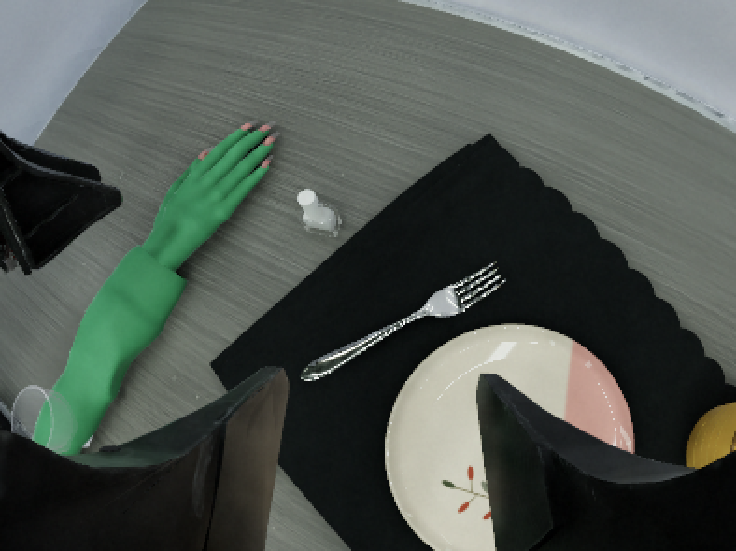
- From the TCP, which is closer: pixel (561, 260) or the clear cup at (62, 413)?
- The closer one is pixel (561, 260).
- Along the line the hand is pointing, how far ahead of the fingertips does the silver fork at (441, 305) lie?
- That'd be 19.7 cm.
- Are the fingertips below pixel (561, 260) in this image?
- Yes.
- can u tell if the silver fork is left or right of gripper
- The answer is right.
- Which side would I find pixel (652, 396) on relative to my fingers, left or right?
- Right, as far as I can tell.
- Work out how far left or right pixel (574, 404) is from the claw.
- Just about 15.2 cm right.
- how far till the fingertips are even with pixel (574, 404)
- 11.0 cm more.
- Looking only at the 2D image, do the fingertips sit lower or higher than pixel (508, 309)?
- In the 2D image, the fingertips appear lower than pixel (508, 309).
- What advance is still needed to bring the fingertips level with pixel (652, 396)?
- That'd be 11.0 cm.
